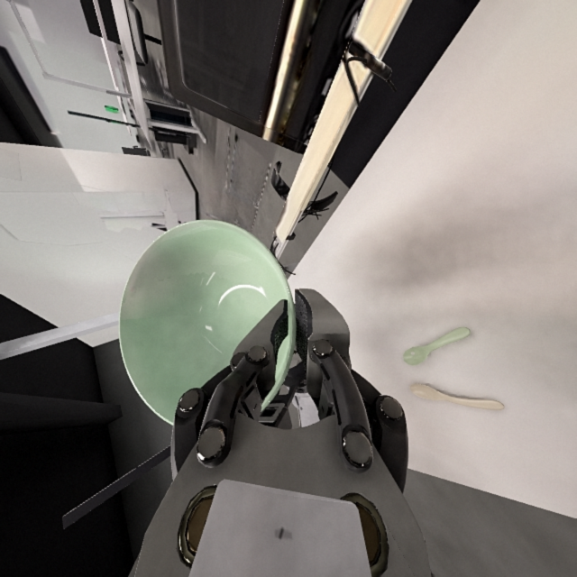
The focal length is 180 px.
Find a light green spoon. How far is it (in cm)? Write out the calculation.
Position in the image: (457, 332)
Endpoints: (403, 360), (470, 332)
Size in the image = sqrt((470 - 403)^2 + (360 - 332)^2) = 73 px
Physical size: about 15.7 cm
Depth = focal length * physical size / size in the image = 180 * 15.7 / 73 = 38.7 cm
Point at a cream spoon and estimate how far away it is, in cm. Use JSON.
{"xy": [489, 404], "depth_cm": 34.7}
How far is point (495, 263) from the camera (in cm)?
29.6
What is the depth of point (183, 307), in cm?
19.4
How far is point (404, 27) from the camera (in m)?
0.488
